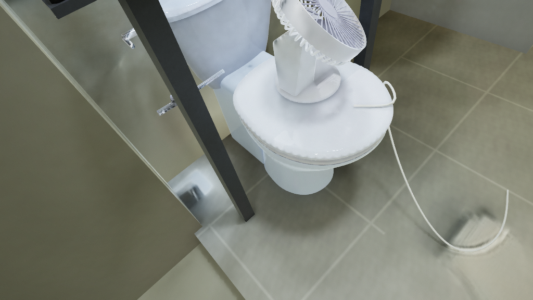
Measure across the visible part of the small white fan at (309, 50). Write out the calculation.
True size ≈ 20.1 cm
Edge pixels: (273, 51), (362, 49)
Size in pixels = √((362 − 273)² + (51 − 49)²) = 89 px
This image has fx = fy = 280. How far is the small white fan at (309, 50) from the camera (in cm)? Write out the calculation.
Distance = focal length × true size ÷ size in pixels = 280 × 20.1 ÷ 89 = 63.2 cm
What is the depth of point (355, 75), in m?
0.76
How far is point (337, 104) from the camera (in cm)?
71.0
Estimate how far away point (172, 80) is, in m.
0.49
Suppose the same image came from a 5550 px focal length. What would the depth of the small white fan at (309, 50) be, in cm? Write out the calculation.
Distance = focal length × true size ÷ size in pixels = 5550 × 20.1 ÷ 89 = 1253.4 cm
